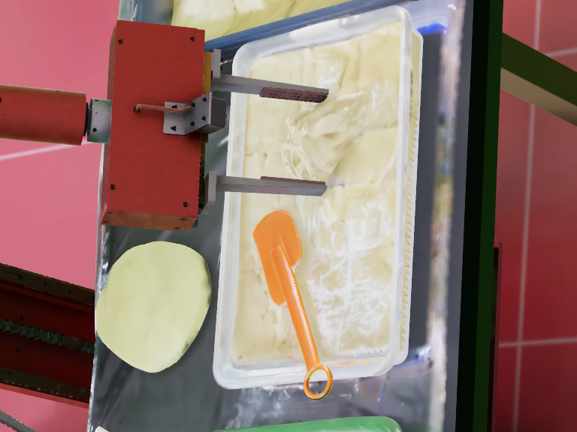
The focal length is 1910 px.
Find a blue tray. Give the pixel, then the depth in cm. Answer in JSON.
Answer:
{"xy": [246, 33], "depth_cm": 165.7}

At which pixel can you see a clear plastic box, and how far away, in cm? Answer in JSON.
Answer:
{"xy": [367, 365], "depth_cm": 149.9}

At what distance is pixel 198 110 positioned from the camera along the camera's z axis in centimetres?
152.6

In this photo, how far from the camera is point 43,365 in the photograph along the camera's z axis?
7.758 feet

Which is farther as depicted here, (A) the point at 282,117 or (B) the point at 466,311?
(A) the point at 282,117

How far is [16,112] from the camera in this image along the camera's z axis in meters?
1.514

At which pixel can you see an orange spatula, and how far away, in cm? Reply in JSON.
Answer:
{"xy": [284, 289], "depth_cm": 157.0}

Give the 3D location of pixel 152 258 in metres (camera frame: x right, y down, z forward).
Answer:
(-0.122, 0.038, 1.713)

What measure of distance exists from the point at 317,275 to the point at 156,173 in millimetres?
160

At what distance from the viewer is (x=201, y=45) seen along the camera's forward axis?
1564 millimetres

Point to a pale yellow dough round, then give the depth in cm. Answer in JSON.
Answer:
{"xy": [172, 299], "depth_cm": 170.1}

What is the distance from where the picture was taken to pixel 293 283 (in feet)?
5.137

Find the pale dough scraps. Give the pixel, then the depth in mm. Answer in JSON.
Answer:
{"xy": [325, 130], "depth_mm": 1573}

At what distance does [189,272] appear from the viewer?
5.557 feet

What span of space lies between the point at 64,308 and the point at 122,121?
35.70 inches

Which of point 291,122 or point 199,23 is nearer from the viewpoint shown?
point 291,122

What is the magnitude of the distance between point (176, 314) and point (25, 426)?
0.202 meters

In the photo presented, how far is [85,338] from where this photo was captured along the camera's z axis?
2.423 meters

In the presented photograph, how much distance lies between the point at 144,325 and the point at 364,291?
0.878ft

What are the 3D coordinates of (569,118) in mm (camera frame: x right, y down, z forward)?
(349, -121, 2364)

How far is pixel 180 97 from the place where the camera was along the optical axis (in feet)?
5.075
